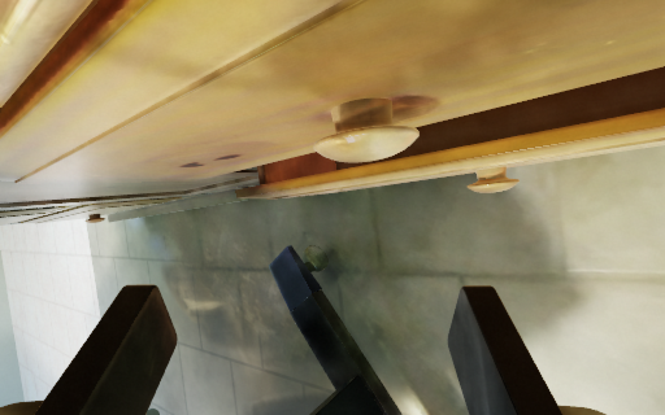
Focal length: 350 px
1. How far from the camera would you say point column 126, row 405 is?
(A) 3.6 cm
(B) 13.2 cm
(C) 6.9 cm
C
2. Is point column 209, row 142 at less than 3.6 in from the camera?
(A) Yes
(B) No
B
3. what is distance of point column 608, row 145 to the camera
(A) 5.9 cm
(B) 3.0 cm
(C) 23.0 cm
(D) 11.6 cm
C
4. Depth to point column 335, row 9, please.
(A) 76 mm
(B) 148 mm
A
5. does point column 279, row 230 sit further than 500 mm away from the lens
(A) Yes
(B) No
A
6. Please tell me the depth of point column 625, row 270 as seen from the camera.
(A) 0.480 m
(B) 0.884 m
A
